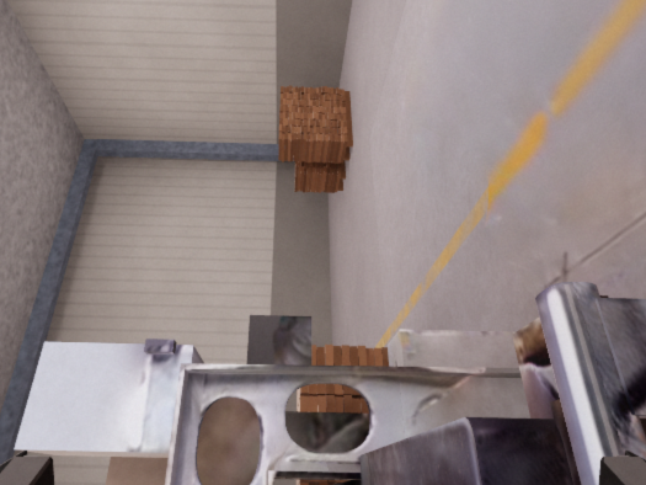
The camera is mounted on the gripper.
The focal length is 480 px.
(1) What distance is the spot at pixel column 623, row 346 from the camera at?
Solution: 29.0 centimetres from the camera.
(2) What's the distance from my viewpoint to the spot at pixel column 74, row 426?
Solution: About 89.7 centimetres.
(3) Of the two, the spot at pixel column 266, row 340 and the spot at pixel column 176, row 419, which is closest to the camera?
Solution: The spot at pixel column 176, row 419 is closer to the camera.
